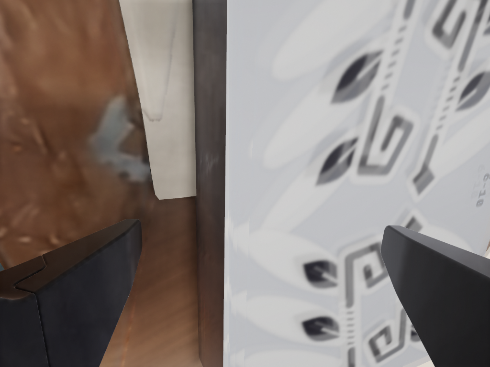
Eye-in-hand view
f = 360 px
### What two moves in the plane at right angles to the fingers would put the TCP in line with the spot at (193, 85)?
Move 1.0 inches left and 1.7 inches up to align with the spot at (193, 85).

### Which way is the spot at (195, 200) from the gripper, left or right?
Left, judging by the image.

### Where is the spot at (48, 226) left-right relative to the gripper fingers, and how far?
Roughly 3.1 inches left for the spot at (48, 226).

